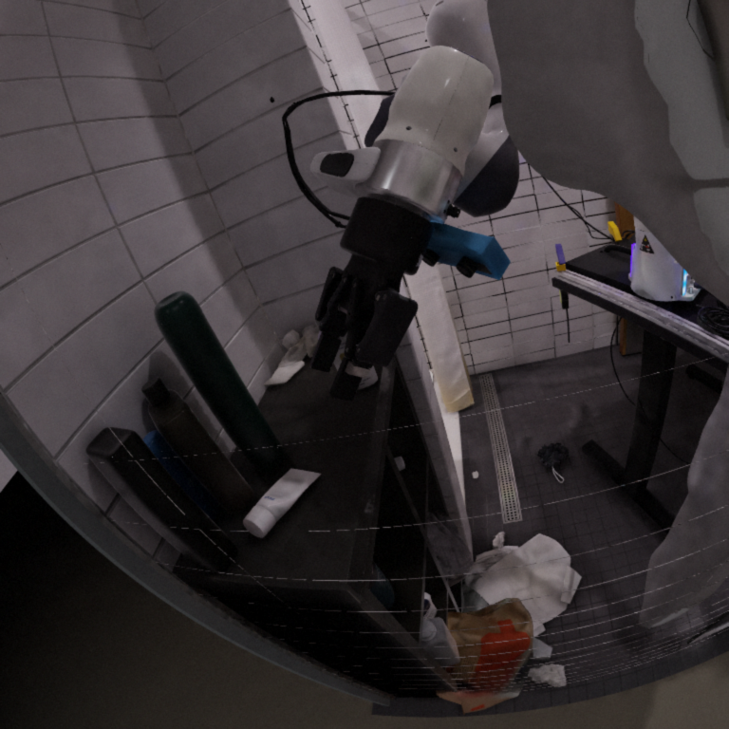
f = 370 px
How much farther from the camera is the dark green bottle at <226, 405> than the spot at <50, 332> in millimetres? About 113 millimeters.
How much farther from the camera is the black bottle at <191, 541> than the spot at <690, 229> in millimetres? About 194 millimeters.
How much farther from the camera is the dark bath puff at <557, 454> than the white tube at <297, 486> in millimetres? About 884 millimeters.
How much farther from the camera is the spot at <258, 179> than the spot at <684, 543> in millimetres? About 218 millimeters.
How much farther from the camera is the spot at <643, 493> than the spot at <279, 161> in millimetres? About 470 millimeters.
